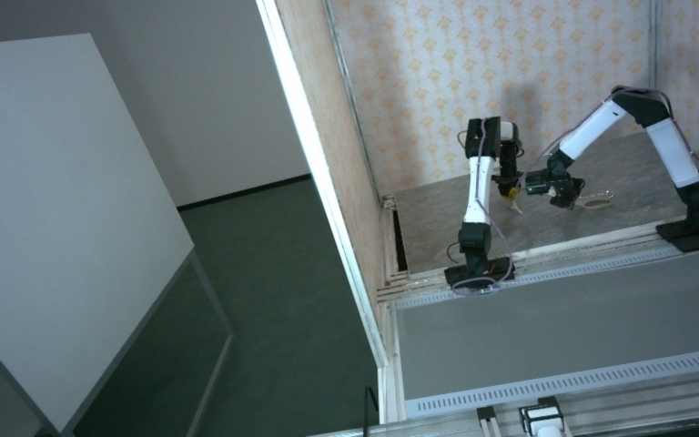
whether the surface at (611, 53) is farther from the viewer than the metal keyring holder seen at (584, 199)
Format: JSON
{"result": true}
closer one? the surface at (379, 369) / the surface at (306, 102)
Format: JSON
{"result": "surface at (306, 102)"}
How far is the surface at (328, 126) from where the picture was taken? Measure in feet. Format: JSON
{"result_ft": 3.8}
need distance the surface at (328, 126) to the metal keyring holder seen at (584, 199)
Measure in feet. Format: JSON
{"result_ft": 3.0}
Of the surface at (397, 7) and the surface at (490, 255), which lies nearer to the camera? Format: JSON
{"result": "surface at (490, 255)"}
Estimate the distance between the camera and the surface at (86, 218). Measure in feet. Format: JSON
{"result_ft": 5.1}
